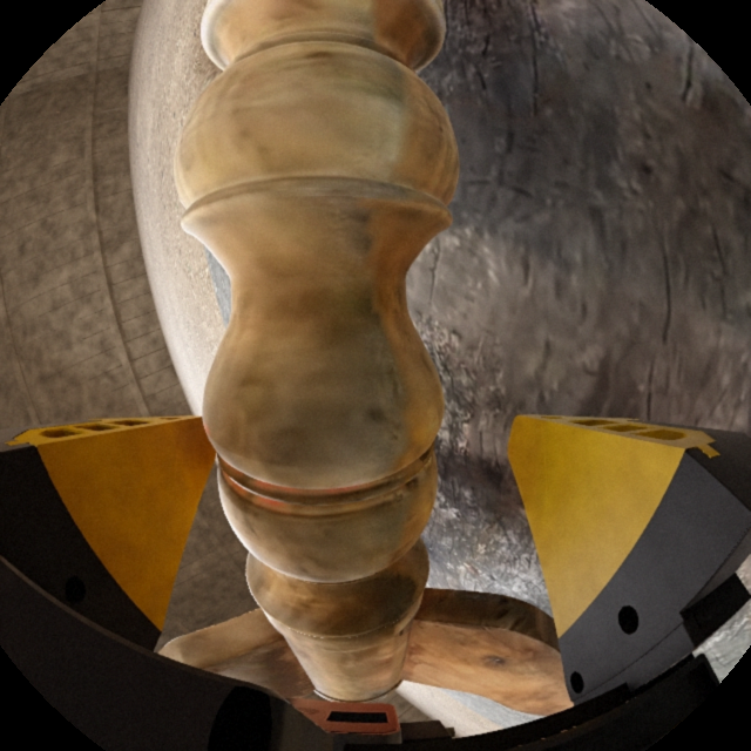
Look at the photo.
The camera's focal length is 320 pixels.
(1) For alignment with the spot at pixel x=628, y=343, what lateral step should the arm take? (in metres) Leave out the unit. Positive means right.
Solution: +0.103
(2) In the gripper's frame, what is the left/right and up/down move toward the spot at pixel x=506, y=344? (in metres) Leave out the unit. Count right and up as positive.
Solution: +0.066, +0.016
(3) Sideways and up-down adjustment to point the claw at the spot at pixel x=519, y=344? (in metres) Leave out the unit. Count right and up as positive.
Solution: +0.071, +0.017
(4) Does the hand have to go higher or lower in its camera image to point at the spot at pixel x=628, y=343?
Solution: up
